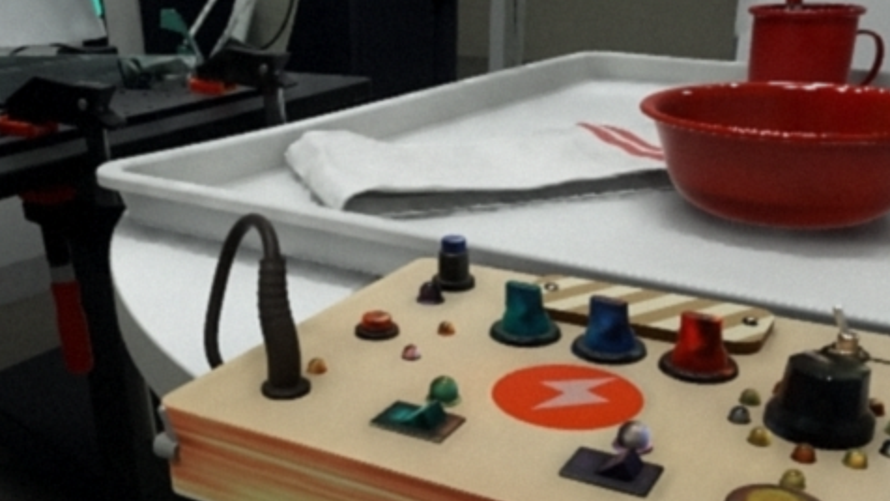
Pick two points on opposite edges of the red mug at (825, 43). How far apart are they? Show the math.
True size ≈ 11.3 cm
Opposite edges: (749, 41), (884, 45)
Size in pixels = √((884 - 749)² + (45 - 41)²) = 135 px
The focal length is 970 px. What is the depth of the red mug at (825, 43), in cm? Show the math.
Depth = focal length × true size / size in pixels = 970 × 11.3 / 135 = 81.2 cm
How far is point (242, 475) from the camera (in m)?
0.261
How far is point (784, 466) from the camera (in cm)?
23.3
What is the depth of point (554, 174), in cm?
58.4
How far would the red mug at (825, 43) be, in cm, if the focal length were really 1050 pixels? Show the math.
Depth = focal length × true size / size in pixels = 1050 × 11.3 / 135 = 87.9 cm
